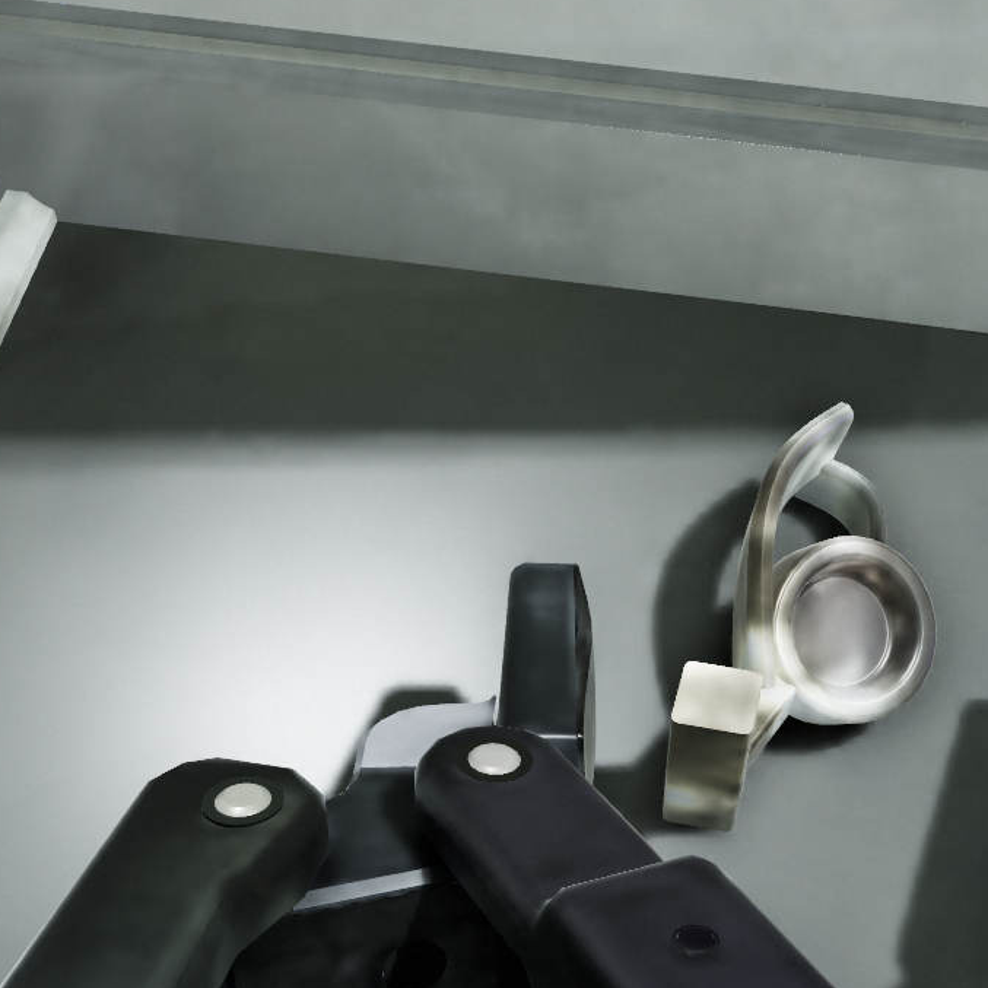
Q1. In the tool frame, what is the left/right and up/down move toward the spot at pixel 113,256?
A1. The move is 9.6 cm to the left and 2.8 cm up.

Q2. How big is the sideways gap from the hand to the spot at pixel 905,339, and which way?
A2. For the spot at pixel 905,339: 1.5 cm to the right.

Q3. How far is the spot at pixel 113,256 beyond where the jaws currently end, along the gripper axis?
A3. It's 6.0 cm.

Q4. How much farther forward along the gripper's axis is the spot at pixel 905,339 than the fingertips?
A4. The spot at pixel 905,339 is 5.2 cm ahead.

